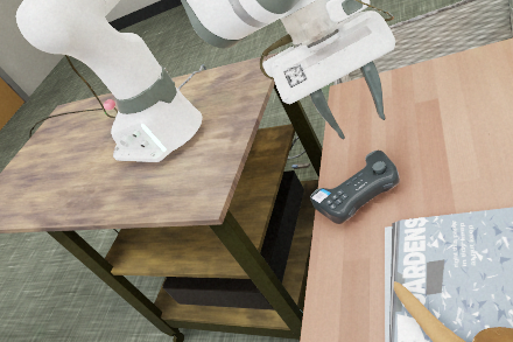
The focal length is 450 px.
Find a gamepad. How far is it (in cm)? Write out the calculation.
Pixel: (344, 202)
Endpoints: (320, 212), (392, 162)
Size in pixels = sqrt((392 - 320)^2 + (212 - 162)^2) = 88 px
Real size ≈ 14.9 cm
Distance from the camera = focal length * real size / size in pixels = 450 * 14.9 / 88 = 76.2 cm
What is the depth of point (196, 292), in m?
1.148
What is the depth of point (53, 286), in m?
1.815
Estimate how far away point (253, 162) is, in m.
1.170
